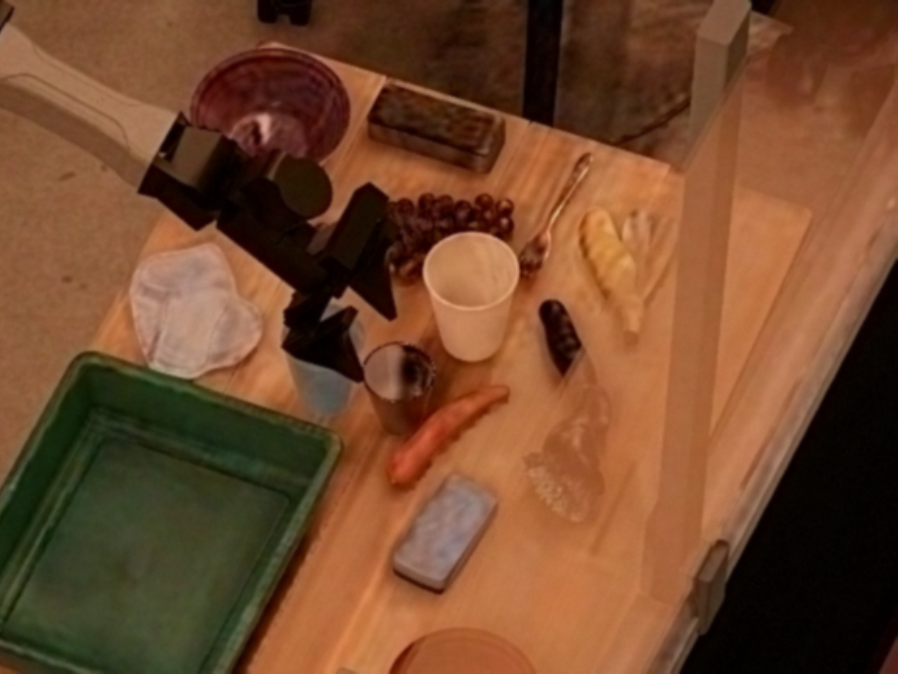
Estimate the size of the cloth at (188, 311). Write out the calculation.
Real size ≈ 10.5 cm
Edges: (135, 329), (238, 295)
Size in the image = √((238 - 135)² + (329 - 295)²) = 108 px
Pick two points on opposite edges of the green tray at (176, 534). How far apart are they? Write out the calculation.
Real size ≈ 28.3 cm
Edges: (10, 469), (266, 604)
Size in the image = √((266 - 10)² + (604 - 469)²) = 289 px
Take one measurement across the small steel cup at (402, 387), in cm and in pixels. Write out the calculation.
Real size ≈ 6.4 cm
Edges: (369, 398), (434, 377)
Size in the image = √((434 - 369)² + (398 - 377)²) = 68 px
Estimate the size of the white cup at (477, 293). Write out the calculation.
Real size ≈ 12.4 cm
Edges: (460, 233), (494, 352)
Size in the image = √((494 - 460)² + (352 - 233)²) = 124 px
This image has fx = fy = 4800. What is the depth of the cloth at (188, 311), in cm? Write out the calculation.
Depth = focal length · real size / size in the image = 4800 · 10.5 / 108 = 466.7 cm
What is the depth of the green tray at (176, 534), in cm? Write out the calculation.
Depth = focal length · real size / size in the image = 4800 · 28.3 / 289 = 470.0 cm
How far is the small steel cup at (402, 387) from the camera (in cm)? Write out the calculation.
Depth = focal length · real size / size in the image = 4800 · 6.4 / 68 = 451.8 cm
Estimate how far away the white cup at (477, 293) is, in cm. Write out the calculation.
Depth = focal length · real size / size in the image = 4800 · 12.4 / 124 = 480.0 cm
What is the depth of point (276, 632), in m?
4.444
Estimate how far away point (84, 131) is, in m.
4.375
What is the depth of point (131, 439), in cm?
457.1
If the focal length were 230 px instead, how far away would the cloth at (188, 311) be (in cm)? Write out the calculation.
Depth = focal length · real size / size in the image = 230 · 10.5 / 108 = 22.4 cm
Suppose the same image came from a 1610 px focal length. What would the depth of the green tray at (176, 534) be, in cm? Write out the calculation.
Depth = focal length · real size / size in the image = 1610 · 28.3 / 289 = 157.7 cm
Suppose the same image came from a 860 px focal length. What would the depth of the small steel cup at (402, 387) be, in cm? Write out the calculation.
Depth = focal length · real size / size in the image = 860 · 6.4 / 68 = 80.9 cm
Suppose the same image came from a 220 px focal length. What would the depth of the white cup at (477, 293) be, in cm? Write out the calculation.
Depth = focal length · real size / size in the image = 220 · 12.4 / 124 = 22.0 cm
